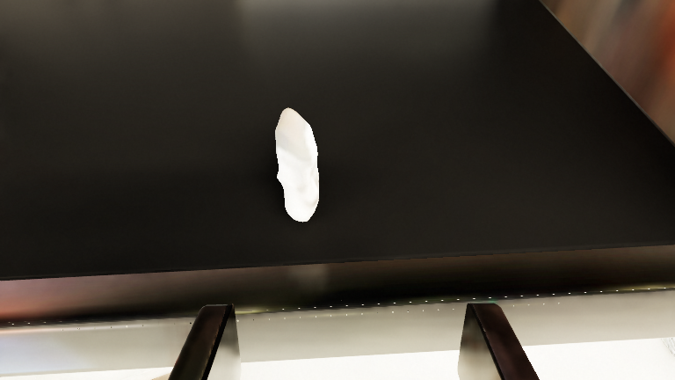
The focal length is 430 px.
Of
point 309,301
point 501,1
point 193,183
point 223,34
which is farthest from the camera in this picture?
point 501,1

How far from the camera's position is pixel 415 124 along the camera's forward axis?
250mm

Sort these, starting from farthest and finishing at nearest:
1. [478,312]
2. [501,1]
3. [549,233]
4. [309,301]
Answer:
[501,1]
[549,233]
[309,301]
[478,312]

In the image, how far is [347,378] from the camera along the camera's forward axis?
2.587 feet

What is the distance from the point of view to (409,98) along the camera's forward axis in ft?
0.882

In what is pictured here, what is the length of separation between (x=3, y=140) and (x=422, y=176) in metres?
0.237

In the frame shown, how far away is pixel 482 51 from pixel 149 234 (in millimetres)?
252

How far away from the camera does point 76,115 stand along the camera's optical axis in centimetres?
26.0

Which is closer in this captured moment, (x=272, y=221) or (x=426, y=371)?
(x=272, y=221)

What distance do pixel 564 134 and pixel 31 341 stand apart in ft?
0.912

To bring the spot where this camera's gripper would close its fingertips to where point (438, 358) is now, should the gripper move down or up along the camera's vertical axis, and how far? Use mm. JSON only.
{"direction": "down", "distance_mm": 287}

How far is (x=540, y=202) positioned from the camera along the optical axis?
20.7 cm

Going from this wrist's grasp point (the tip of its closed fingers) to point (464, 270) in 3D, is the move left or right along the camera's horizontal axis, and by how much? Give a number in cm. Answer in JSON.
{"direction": "right", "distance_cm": 5.1}

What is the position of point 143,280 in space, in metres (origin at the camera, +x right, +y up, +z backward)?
(-0.081, -0.038, -0.180)

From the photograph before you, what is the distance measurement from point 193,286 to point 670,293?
0.637ft

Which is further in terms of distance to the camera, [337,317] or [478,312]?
[337,317]

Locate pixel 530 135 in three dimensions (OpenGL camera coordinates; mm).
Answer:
(109, 31, -242)

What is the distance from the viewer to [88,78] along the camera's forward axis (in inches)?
11.38

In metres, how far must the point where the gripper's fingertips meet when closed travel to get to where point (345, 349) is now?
0.103

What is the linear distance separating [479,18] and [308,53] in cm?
14.5

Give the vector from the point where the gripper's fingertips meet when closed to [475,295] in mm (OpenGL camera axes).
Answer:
(51, -9, -66)

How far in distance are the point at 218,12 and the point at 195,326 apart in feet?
1.083

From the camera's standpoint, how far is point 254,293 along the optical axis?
0.567 feet

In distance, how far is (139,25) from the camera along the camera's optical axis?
1.126ft

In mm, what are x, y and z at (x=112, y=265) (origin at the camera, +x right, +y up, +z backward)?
(-97, -32, -185)

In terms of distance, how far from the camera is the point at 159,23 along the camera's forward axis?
346 millimetres

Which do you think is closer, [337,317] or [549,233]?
[337,317]
